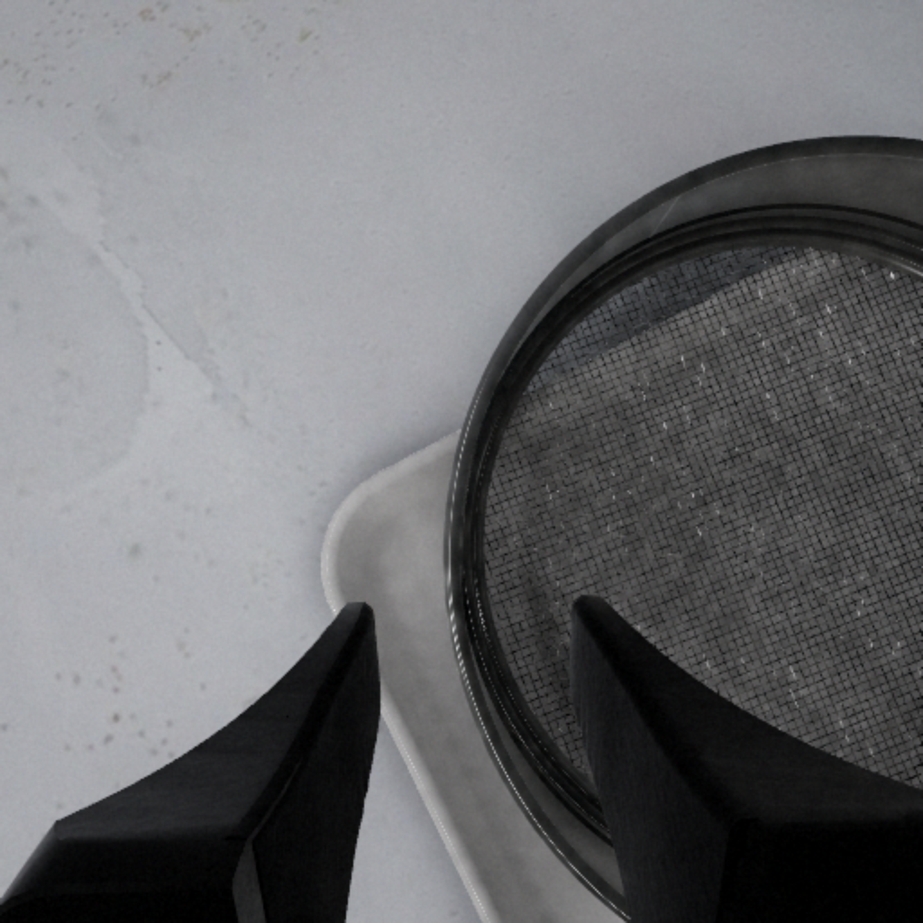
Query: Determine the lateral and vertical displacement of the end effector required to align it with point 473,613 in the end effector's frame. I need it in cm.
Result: Right 0.1 cm / down 2.5 cm.
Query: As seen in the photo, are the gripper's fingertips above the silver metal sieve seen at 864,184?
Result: No.
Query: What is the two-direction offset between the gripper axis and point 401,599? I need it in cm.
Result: Left 2.1 cm / down 3.2 cm.
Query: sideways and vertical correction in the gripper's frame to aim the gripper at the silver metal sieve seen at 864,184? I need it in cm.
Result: Right 10.7 cm / up 9.1 cm.
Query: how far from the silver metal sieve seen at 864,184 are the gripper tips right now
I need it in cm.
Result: 16.0 cm.
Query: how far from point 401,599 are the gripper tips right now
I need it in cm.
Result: 7.8 cm.
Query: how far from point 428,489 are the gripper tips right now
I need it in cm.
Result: 7.9 cm.
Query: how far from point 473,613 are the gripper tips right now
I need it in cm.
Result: 5.4 cm.
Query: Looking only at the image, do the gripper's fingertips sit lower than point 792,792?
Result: No.
